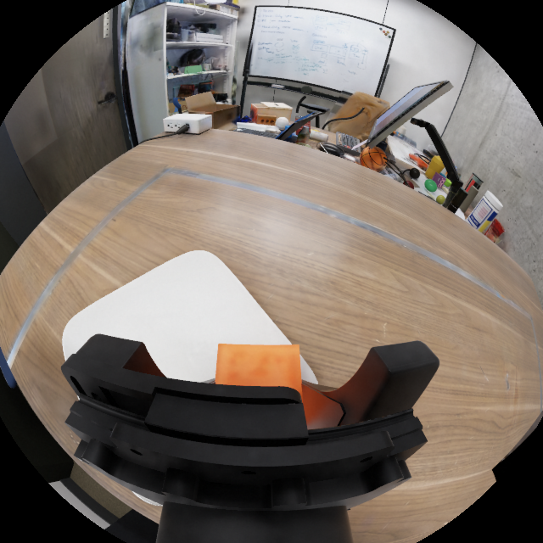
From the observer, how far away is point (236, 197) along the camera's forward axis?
0.324 m

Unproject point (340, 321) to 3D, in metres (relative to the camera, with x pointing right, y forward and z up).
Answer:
(0.076, 0.221, -0.056)

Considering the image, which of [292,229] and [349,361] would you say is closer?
[349,361]

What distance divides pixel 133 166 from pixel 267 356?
49.3 centimetres

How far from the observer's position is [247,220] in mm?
295

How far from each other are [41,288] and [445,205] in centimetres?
106.9

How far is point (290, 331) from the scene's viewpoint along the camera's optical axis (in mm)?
210

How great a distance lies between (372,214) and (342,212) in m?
0.067

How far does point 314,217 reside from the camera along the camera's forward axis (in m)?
0.316

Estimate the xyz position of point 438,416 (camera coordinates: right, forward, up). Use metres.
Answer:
(0.201, 0.156, -0.175)

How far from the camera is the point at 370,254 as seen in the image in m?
0.286

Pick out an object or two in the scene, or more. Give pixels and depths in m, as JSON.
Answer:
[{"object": "white box", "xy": [198, 125], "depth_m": 0.460}, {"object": "white wipes canister", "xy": [484, 216], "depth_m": 0.579}]

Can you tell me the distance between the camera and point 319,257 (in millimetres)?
270

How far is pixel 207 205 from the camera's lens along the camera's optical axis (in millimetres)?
306

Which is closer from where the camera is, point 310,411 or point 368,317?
point 310,411

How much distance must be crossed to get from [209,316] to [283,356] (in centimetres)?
10.0

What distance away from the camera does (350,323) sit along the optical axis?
8.70 inches

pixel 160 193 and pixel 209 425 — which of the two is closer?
pixel 209 425
